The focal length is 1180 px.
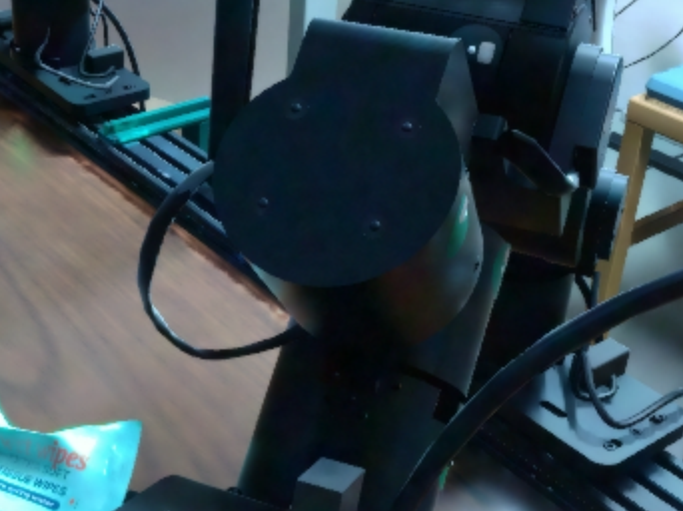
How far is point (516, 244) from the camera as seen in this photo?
1.821ft

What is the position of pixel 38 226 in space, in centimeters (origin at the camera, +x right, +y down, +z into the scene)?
(-20.8, -2.0, 79.7)

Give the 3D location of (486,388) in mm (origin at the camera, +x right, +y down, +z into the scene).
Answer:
(29, 27, 237)

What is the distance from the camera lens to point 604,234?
54.9 cm

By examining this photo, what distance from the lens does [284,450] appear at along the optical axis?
0.32m

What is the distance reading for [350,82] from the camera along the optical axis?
10.76 inches

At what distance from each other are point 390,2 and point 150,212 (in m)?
0.49

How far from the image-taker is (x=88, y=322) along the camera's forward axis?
0.70 metres

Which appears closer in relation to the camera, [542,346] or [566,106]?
[542,346]

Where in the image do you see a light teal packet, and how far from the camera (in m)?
(70, 482), 0.535 m

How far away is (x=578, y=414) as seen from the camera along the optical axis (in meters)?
0.59

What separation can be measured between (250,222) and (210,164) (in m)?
0.02

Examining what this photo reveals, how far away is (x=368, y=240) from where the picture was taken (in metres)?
0.26

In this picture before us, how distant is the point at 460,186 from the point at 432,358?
0.260 ft

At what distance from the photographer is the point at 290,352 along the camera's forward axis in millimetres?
338

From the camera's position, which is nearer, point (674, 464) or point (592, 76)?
point (592, 76)

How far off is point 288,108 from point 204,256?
1.679 ft

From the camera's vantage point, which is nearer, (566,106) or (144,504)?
(144,504)
